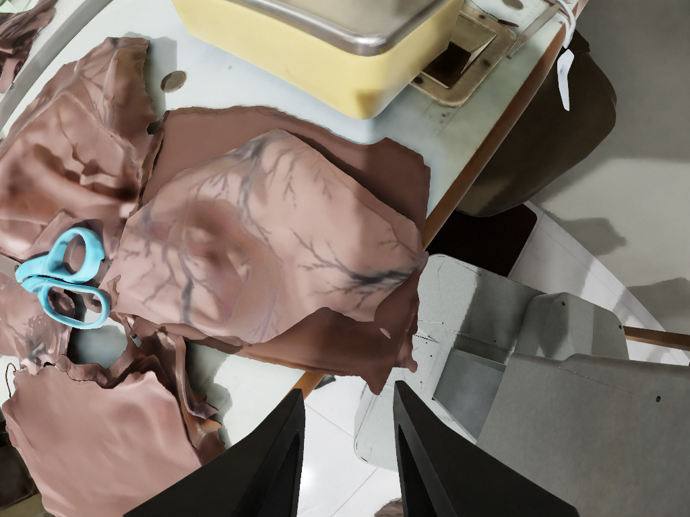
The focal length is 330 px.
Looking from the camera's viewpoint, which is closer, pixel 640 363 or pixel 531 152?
pixel 640 363

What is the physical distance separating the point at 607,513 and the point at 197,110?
0.416m

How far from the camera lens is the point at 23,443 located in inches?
6.47

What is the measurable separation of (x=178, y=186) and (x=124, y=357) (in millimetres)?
124

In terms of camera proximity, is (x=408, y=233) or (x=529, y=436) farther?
(x=529, y=436)

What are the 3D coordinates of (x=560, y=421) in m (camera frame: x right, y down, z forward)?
(0.187, 0.141, 0.225)

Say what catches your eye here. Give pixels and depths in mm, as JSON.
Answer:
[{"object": "small round disc", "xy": [179, 78], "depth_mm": 237}, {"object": "blue scissors", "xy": [33, 267], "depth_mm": 182}, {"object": "pale bent strip", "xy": [563, 65], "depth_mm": 254}]

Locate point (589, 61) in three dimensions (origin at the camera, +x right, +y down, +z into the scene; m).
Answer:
(0.395, -0.318, 0.371)

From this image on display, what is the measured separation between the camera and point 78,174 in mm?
187

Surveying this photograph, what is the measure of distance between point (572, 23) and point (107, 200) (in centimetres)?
47.1

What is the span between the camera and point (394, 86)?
0.194 metres

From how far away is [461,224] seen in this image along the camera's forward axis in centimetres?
97.5

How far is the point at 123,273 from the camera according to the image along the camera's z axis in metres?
0.190

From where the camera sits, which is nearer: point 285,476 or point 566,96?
point 285,476

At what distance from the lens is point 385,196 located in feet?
0.689

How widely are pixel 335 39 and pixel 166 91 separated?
7.18 inches

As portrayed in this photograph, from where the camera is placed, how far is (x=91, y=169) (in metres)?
0.188

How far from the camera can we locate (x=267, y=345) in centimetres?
19.2
